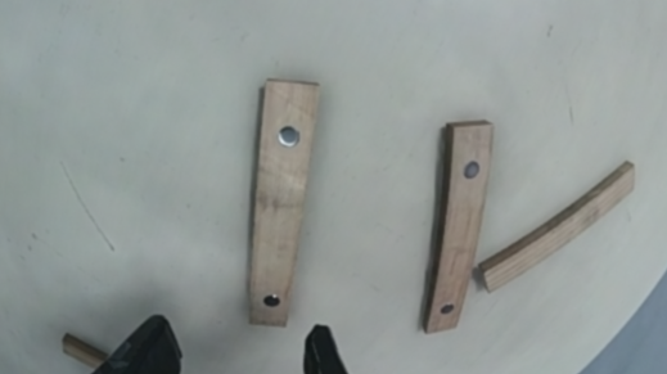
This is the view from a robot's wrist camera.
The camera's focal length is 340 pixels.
Measured from the fingertips, the brown wooden stick located at [89, 359] is 6.1 in away.
My fingers reach the wooden stick located at [284, 215] once I move 0.5 in right, 0.9 in up and 1.6 in forward.
The lateral move that lines the hand up with pixel [23, 230] is 5.1 in left.
In the gripper's forward direction, the gap from the tips to pixel [329, 207] measures 2.0 in.
To grasp pixel [462, 360], the jaws have to slide right.
